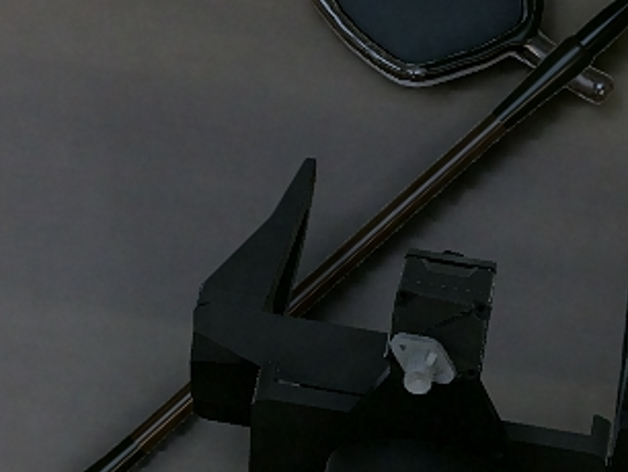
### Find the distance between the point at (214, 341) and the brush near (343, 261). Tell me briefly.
My estimate is 0.4 ft.

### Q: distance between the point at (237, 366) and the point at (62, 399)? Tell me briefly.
Just about 0.4 ft.

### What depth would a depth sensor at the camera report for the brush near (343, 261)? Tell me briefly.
4.5 ft or so.

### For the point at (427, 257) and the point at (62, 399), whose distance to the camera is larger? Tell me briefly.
Probably the point at (62, 399).

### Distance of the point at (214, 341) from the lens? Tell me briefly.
The point at (214, 341) sits about 4.1 ft away.

